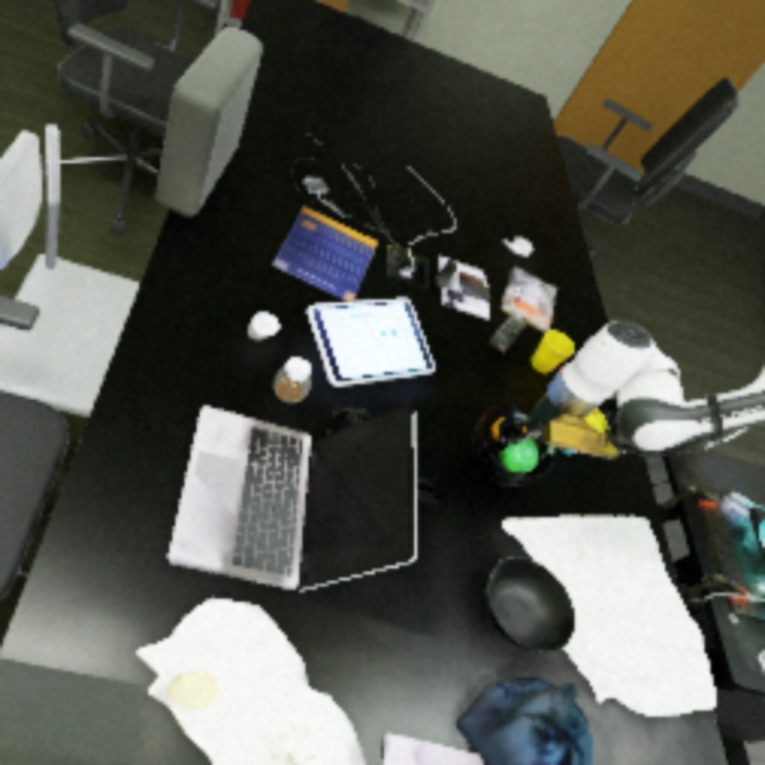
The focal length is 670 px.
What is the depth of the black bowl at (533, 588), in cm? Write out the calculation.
True size ≈ 15.5 cm
Opposite edges: (530, 559), (530, 649)
Size in the image = 649 − 559 = 90 px
Distance from the camera = focal length × true size / size in the image = 670 × 15.5 / 90 = 115.4 cm
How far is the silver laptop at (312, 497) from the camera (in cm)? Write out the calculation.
True size ≈ 38.9 cm
Opposite edges: (182, 497), (417, 497)
Size in the image = 417 − 182 = 235 px
Distance from the camera = focal length × true size / size in the image = 670 × 38.9 / 235 = 110.9 cm
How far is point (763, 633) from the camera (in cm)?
136.2
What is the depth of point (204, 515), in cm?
110.6
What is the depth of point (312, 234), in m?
1.664
